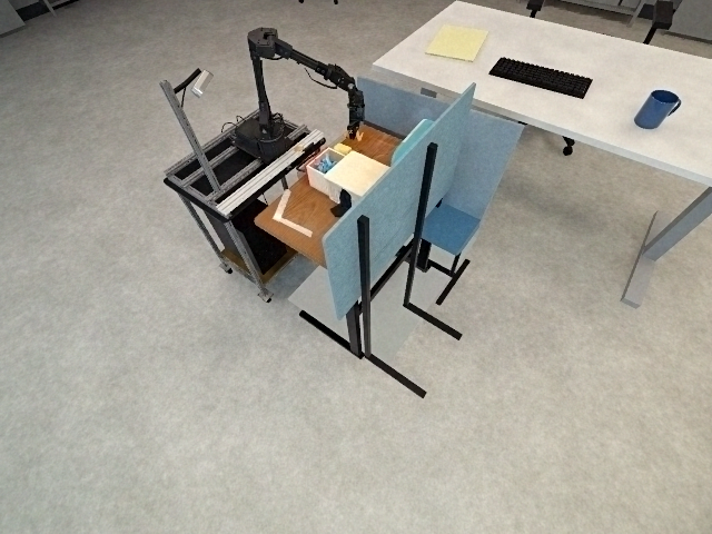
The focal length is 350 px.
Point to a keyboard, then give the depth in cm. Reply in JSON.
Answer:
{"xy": [511, 71], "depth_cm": 137.2}

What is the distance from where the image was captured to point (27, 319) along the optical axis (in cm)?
169.3

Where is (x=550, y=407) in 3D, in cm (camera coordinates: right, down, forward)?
(76.4, 55.4, 138.1)

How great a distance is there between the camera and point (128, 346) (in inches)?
62.80

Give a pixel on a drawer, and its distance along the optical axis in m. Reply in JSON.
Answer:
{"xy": [322, 184], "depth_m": 1.126}

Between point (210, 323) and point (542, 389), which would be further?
point (210, 323)

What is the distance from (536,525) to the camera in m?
1.179

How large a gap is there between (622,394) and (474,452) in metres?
0.652

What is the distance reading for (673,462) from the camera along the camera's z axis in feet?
4.144

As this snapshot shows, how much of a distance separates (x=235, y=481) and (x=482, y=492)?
0.889 m

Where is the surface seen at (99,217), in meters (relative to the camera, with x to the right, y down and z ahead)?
(-1.497, -0.289, 2.049)

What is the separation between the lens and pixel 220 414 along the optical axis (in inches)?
55.77

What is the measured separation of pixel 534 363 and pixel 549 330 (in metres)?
0.177

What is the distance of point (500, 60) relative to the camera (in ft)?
4.710

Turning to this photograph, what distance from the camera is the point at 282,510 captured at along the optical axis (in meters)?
1.232

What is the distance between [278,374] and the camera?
149.7 centimetres

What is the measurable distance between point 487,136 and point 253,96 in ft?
7.055

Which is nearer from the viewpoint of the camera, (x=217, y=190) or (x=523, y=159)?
(x=217, y=190)

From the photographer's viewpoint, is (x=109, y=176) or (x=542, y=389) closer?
(x=542, y=389)

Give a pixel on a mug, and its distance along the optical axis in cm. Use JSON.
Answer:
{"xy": [655, 112], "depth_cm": 112.8}
